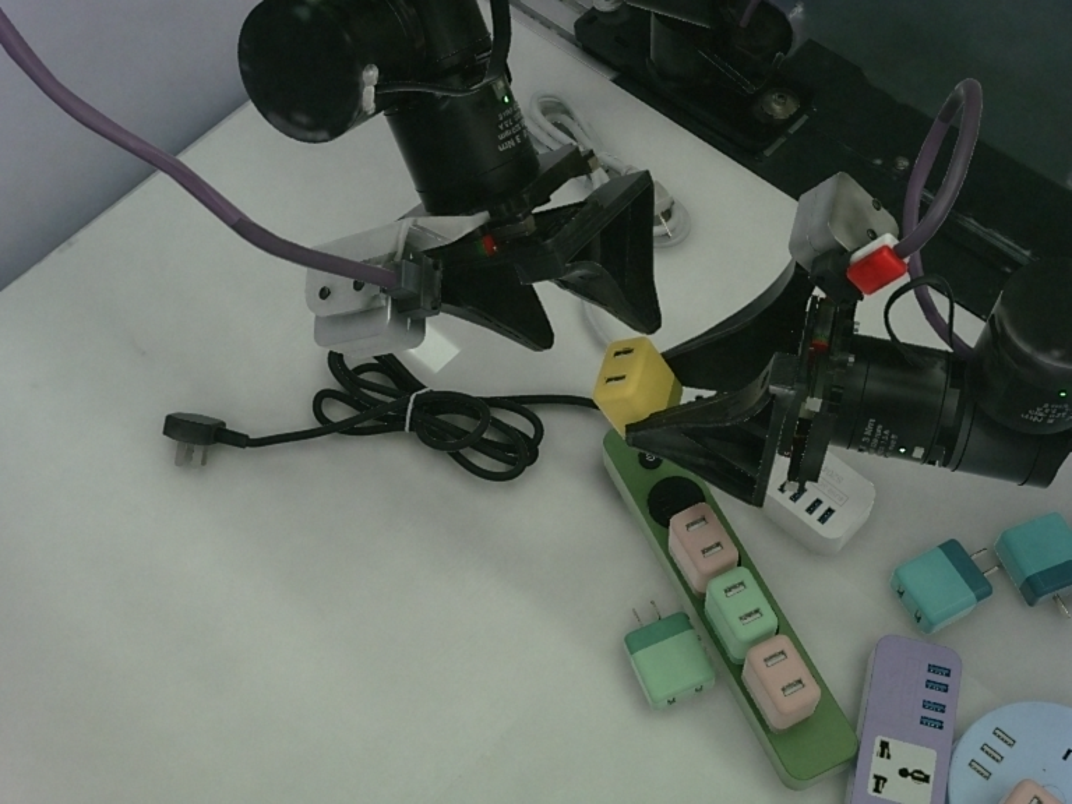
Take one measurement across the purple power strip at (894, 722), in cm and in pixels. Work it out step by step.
True size ≈ 5.2 cm
Endpoints: (858, 717), (953, 730)
Apparent size = sqrt((953 - 858)^2 + (730 - 717)^2) = 96 px
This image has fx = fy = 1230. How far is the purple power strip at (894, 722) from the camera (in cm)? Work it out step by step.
Distance = focal length * true size / apparent size = 1230 * 5.2 / 96 = 66.6 cm
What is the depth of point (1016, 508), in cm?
78.7
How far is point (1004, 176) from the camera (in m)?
0.914
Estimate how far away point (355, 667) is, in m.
0.769
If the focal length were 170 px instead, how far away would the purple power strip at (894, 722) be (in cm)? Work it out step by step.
Distance = focal length * true size / apparent size = 170 * 5.2 / 96 = 9.2 cm
